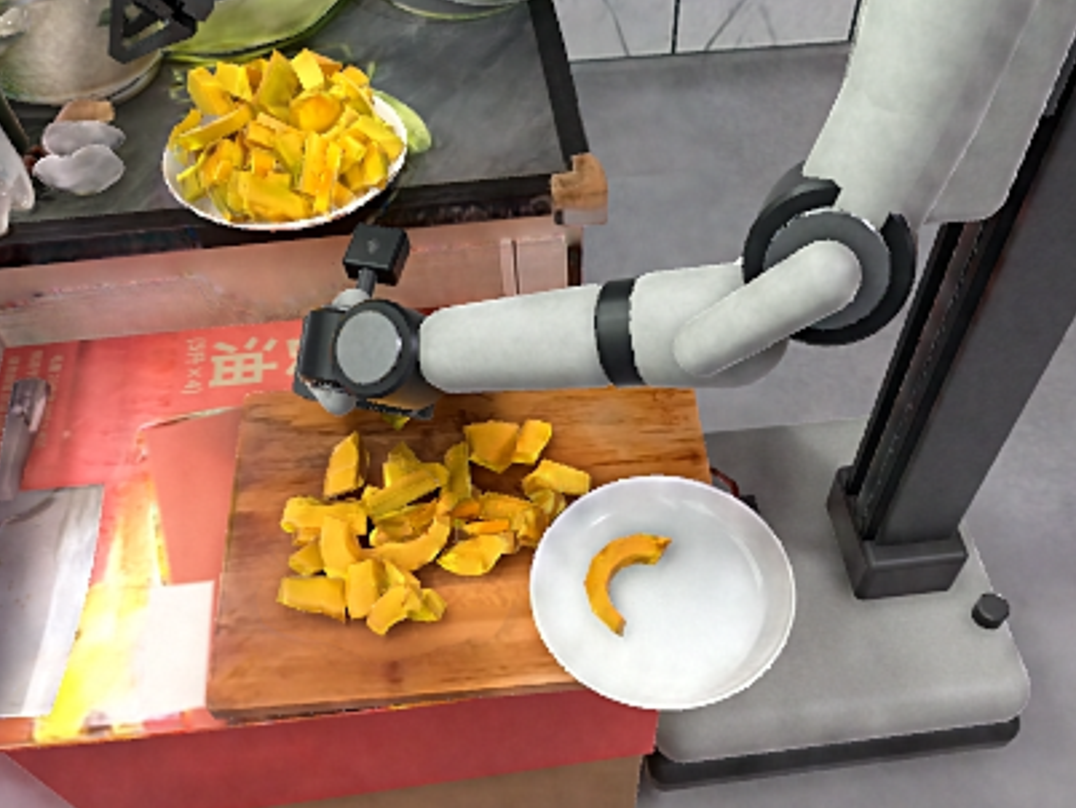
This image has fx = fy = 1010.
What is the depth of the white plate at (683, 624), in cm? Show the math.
Physical span ~ 20.1 cm
Opposite edges: (530, 592), (794, 592)
Span in pixels = 794 - 530 = 264 px
Distance from the camera = focal length * physical span / span in pixels = 1010 * 20.1 / 264 = 76.9 cm
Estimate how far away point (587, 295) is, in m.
0.584
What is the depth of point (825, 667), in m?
1.229
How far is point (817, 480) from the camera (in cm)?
138.9
